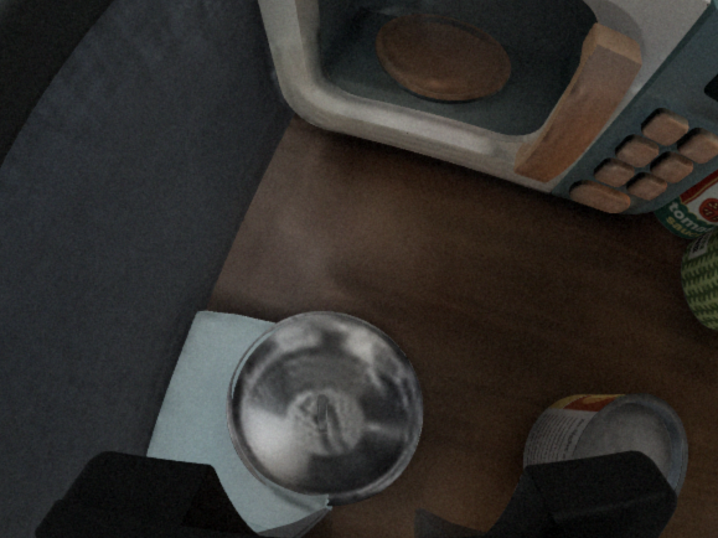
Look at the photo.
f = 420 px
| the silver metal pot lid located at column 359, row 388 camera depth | 7.4 inches |
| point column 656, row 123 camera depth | 5.3 inches |
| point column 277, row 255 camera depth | 8.6 inches |
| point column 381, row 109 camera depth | 8.3 inches |
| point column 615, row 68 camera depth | 4.4 inches |
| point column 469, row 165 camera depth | 8.8 inches |
